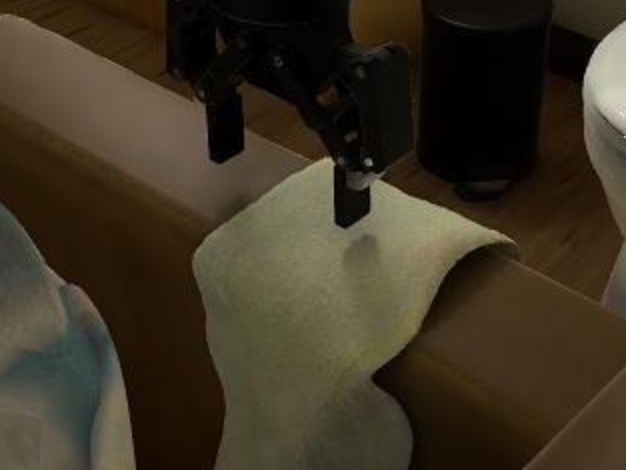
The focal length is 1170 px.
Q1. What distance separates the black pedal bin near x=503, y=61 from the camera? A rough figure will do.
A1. 172 cm

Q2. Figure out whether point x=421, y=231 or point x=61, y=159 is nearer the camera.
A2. point x=421, y=231

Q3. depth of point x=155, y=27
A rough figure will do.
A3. 230 cm

